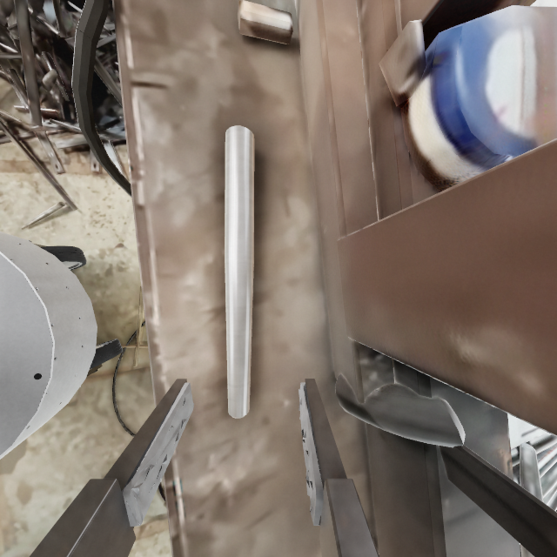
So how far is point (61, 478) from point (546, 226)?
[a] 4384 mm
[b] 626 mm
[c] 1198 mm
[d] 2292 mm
c
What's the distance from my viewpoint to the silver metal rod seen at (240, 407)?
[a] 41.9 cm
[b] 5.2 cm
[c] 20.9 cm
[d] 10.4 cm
d
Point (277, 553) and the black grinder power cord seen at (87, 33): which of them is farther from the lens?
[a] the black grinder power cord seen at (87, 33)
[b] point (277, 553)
b
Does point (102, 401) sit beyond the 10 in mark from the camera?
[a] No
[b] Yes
b
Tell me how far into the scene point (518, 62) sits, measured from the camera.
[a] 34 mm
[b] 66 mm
b
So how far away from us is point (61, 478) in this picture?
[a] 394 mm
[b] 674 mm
b
